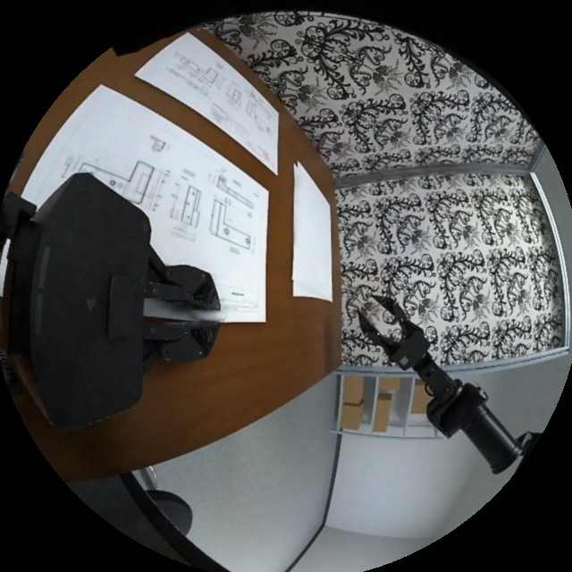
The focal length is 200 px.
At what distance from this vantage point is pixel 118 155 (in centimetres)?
11.0

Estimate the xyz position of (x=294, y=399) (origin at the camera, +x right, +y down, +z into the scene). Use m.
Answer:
(0.082, 1.103, 1.765)

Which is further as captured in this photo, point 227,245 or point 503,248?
point 503,248

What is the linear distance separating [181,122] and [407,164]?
75.4cm

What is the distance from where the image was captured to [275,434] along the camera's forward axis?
1.46 m

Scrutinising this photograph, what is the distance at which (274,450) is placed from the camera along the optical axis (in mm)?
1416

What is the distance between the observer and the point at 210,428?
182mm

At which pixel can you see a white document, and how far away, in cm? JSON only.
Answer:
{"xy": [206, 84], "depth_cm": 18.2}

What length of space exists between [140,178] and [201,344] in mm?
157

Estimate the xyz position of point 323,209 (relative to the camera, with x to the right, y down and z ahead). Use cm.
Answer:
(10.3, -21.3, 53.6)

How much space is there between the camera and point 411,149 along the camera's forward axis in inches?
19.24

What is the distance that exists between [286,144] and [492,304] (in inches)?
30.17

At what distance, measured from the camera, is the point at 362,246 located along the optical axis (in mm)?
683

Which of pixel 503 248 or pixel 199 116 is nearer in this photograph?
pixel 199 116

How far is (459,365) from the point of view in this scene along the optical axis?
1.439 ft

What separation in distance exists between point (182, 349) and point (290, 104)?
600 mm

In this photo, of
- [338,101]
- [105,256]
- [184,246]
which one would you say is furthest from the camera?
[338,101]

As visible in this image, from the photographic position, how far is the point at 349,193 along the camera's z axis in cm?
73.3
